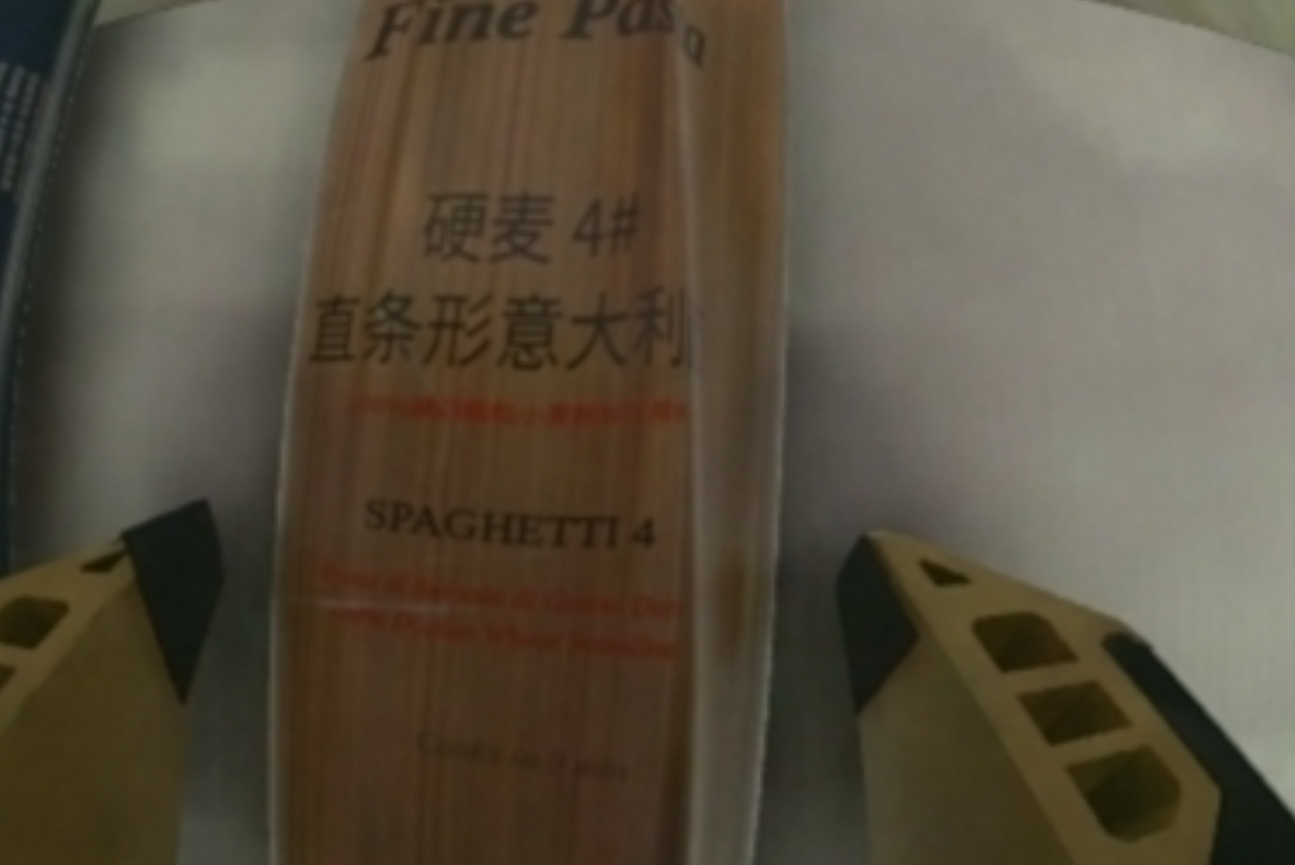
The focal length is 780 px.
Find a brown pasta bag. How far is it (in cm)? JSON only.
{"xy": [508, 449], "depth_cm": 9.0}
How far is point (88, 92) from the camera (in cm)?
12.7
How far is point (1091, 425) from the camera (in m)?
0.113
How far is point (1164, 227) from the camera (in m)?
0.119
